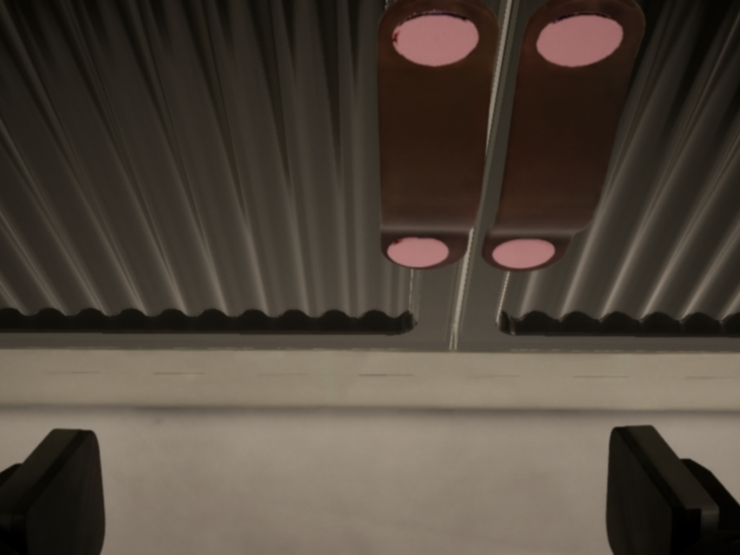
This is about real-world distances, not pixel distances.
the spot at pixel <128, 477> to the spot at pixel <360, 408> straight line = 7.7 centimetres
the spot at pixel <283, 414> to the spot at pixel <580, 478> straight line = 9.9 centimetres
the spot at pixel <23, 512> to the spot at pixel <413, 382> straight line = 19.4 centimetres
